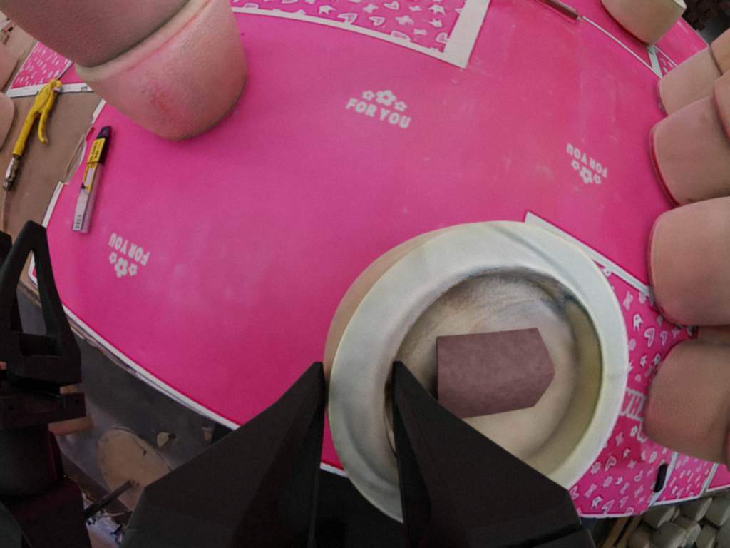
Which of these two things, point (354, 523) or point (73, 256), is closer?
point (73, 256)

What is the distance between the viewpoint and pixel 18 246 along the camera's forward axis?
89 mm

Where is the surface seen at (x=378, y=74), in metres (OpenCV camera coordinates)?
(0.013, -0.199, 0.272)

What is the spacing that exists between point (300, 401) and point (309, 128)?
25.4cm

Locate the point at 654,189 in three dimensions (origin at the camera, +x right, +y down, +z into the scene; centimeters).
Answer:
(37.2, -10.8, 27.4)

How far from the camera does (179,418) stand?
2.808 feet

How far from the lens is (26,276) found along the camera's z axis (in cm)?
24.1

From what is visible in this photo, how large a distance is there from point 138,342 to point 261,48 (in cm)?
33.1

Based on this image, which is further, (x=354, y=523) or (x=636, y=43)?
(x=354, y=523)

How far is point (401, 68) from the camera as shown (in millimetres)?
274

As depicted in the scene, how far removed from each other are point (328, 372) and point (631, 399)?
1.201 ft

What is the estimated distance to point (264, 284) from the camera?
25.1cm

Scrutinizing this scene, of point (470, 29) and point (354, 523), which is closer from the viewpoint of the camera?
point (470, 29)

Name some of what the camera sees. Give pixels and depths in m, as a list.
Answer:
- pale cylinder (151,77): 0.157 m
- yellow air blow gun (48,106): 0.250 m

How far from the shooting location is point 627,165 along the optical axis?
0.27 meters

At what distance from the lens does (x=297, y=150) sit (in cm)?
26.2

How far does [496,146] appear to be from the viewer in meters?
0.27

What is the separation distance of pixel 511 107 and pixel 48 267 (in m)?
0.40
